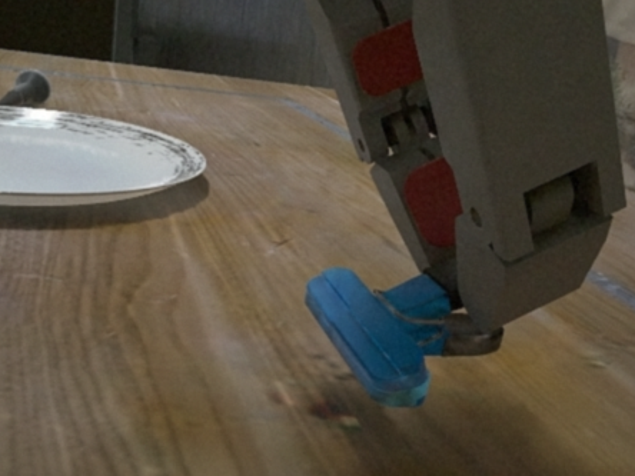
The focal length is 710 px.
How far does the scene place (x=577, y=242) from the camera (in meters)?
0.19

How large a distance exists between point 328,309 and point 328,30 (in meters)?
0.10

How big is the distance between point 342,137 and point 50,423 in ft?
2.07

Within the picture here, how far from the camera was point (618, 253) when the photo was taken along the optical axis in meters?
0.52

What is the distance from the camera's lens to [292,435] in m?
0.24

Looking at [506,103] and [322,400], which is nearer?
[506,103]

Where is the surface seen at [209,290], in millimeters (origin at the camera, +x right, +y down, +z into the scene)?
(-52, 26, 342)

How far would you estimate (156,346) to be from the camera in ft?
0.93

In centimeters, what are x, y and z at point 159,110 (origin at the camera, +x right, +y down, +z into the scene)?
(-17.9, -14.4, 80.8)

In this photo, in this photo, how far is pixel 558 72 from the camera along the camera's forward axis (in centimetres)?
16.3

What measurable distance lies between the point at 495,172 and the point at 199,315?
18.2 cm

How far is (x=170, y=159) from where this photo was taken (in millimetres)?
553

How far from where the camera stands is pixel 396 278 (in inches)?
15.69

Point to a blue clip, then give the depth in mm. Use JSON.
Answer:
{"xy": [425, 303], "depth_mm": 236}

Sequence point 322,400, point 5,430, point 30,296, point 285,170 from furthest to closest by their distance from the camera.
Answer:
point 285,170, point 30,296, point 322,400, point 5,430

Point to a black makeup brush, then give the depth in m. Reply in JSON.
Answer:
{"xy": [36, 83], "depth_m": 0.723}

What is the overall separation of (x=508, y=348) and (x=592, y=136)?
176 millimetres

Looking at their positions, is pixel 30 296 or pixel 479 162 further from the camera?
pixel 30 296

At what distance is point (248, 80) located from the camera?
1.24 meters
